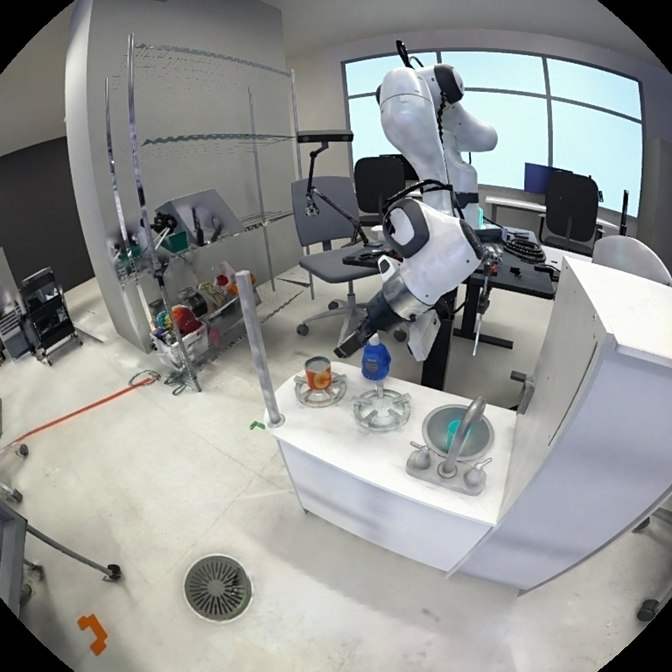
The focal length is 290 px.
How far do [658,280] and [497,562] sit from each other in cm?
68.6

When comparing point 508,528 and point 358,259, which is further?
point 358,259

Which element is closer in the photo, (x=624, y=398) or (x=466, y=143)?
(x=624, y=398)

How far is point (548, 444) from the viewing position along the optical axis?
0.286 metres

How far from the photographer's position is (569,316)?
0.323m

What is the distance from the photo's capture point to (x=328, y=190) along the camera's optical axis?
1.667m

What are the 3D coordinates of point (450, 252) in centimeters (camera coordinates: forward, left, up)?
(39.3, -16.6, 12.1)

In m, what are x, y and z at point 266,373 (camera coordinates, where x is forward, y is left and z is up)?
(0.566, 0.138, -0.074)

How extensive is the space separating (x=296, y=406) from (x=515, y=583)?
2.545 feet

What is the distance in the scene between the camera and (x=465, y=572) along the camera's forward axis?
55.3 cm

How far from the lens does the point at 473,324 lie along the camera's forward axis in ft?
5.259

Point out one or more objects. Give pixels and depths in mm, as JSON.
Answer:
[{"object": "blue bottle", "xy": [380, 360], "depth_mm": 713}, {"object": "faucet spout", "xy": [477, 409], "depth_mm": 417}]

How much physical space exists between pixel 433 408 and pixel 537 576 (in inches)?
21.01

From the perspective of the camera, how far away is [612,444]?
0.739 ft

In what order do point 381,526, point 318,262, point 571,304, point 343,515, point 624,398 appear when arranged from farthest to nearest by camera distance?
point 318,262
point 343,515
point 381,526
point 571,304
point 624,398

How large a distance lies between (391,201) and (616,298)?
0.360 m

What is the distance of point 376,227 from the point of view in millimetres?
1070

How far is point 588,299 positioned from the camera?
0.812ft
